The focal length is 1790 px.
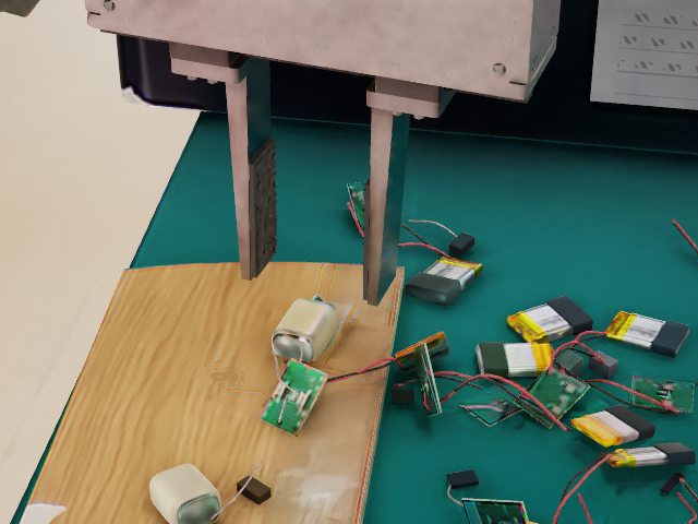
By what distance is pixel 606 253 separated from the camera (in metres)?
0.794

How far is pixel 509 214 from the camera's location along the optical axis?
32.37 inches

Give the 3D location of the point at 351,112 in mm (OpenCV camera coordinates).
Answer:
(1, -73, 877)

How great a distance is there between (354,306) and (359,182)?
0.091 metres

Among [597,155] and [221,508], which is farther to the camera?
[597,155]

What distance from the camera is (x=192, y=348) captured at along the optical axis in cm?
71.5

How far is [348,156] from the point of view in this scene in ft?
2.844

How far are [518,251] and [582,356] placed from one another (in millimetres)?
82

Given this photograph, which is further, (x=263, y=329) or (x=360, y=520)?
(x=263, y=329)

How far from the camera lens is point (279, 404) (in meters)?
0.674

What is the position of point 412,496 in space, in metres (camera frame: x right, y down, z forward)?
(0.023, 0.086, 0.654)

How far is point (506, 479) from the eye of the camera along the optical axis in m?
0.662

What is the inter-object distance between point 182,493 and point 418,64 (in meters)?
0.168

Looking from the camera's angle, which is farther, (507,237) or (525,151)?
(525,151)

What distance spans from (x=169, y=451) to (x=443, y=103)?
0.164 metres

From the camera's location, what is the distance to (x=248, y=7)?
621 millimetres

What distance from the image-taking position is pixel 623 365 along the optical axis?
72.3 centimetres
